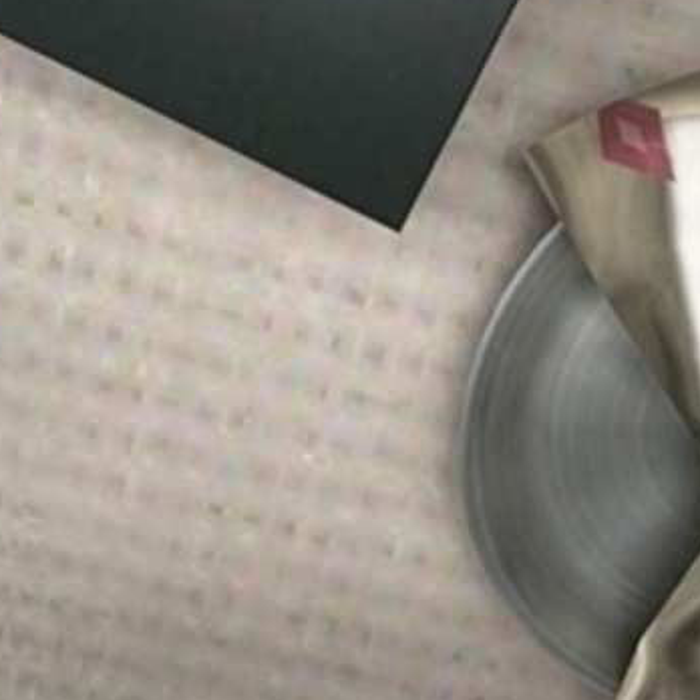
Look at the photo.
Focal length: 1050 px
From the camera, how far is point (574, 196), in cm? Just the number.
19.9
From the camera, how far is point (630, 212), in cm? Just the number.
19.1
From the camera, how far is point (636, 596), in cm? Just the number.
24.7
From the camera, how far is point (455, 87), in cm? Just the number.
13.9
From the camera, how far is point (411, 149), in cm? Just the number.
14.1
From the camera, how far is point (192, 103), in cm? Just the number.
14.1
